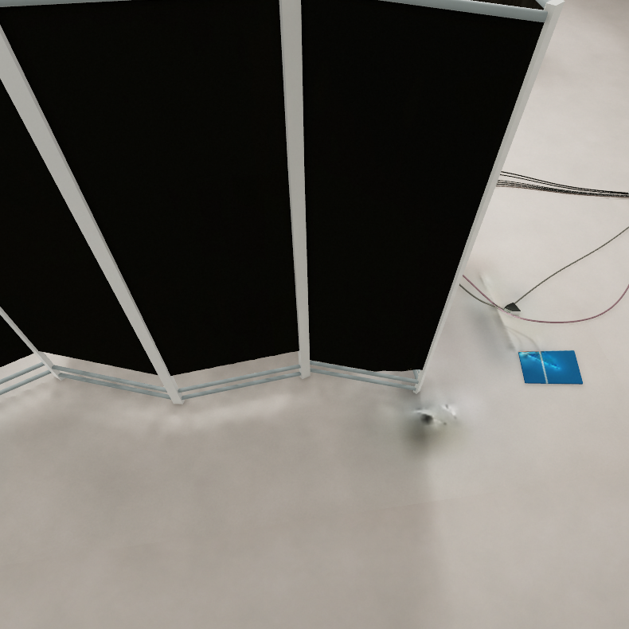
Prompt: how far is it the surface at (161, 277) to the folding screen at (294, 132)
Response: 574 millimeters

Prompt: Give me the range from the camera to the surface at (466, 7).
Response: 878 millimeters

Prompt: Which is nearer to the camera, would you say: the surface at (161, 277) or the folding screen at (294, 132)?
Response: The folding screen at (294, 132)

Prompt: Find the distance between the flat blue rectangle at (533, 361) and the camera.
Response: 2085 millimeters

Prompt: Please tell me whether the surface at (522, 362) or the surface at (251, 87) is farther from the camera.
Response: The surface at (522, 362)

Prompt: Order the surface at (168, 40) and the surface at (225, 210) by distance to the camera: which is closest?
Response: The surface at (168, 40)

